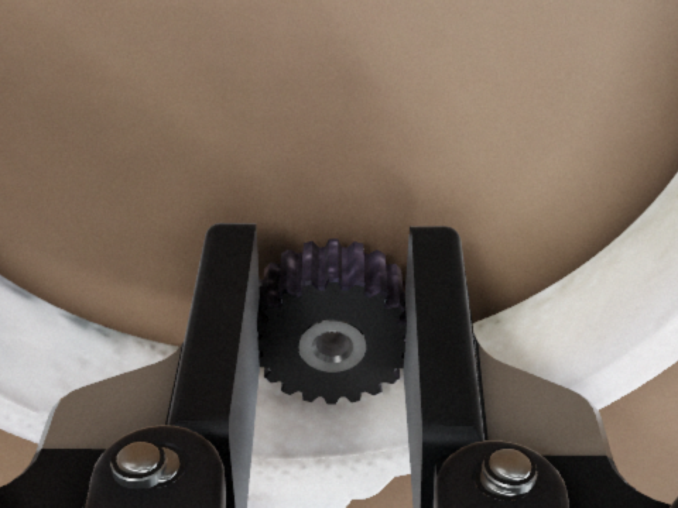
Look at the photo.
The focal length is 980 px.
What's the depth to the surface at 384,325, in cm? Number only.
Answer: 12.9
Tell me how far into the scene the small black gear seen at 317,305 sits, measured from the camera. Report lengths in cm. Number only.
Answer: 12.7
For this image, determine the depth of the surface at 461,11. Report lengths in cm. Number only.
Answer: 11.7
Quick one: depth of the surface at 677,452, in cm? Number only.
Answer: 16.3
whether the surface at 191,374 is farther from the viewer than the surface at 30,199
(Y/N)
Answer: N
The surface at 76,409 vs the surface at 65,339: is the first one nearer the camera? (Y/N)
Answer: Y
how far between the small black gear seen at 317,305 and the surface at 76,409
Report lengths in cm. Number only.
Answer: 3.8
